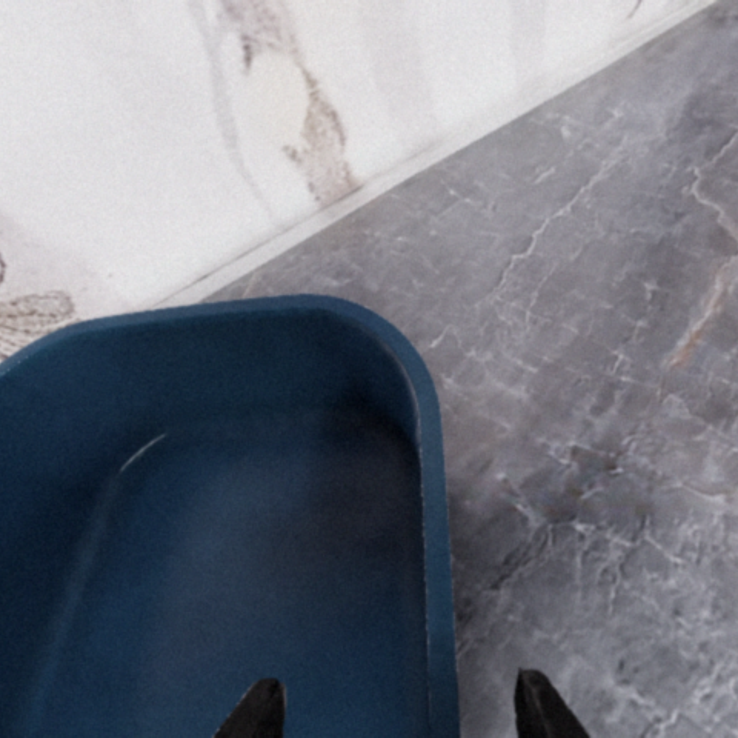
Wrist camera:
[INFO] sideways and up-down TCP shift to point [437, 637]: 8 mm to the right, 6 mm up.
[INFO] fingertip-to-point [460, 39] lateral offset: 39 mm to the right.
[INFO] left or right from the fingertips to point [575, 271]: Right.
[INFO] in-hand camera vertical offset from the gripper axis to point [460, 39]: 193 mm up.
[INFO] fingers-to-point [575, 271] vertical offset, tool frame: 63 mm up.
[INFO] point [575, 271] distance along gripper axis: 161 mm.
